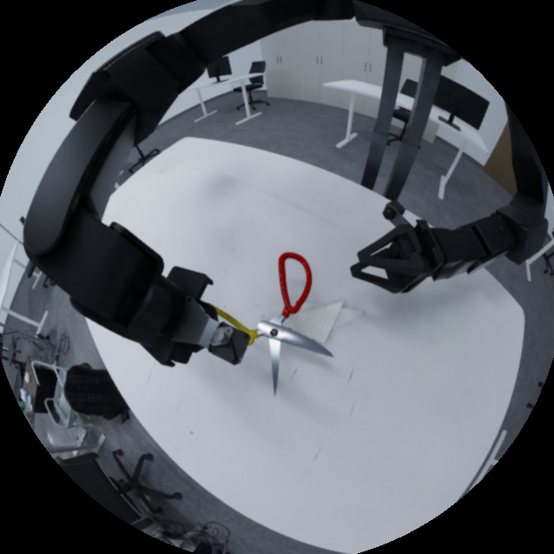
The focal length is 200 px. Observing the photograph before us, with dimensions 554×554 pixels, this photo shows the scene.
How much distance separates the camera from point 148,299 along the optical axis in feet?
0.43

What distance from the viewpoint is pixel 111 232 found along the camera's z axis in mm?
105

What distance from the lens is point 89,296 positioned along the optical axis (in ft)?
0.30

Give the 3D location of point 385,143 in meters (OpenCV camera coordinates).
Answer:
(0.309, -0.381, 0.419)

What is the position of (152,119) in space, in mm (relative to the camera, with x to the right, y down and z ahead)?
(-125, -158, 126)

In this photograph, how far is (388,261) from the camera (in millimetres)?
204

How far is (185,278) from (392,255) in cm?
27.8

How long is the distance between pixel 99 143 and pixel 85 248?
0.08m

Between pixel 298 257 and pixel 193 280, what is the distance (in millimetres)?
169

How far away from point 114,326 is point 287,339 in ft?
0.67

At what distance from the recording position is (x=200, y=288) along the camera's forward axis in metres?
0.18

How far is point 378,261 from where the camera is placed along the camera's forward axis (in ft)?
0.68

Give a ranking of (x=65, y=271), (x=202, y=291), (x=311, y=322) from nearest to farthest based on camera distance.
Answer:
(x=65, y=271) → (x=202, y=291) → (x=311, y=322)

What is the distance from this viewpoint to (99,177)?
98mm

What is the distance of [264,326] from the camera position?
265 millimetres

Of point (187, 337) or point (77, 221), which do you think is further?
point (187, 337)

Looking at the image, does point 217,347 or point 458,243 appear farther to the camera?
point 458,243
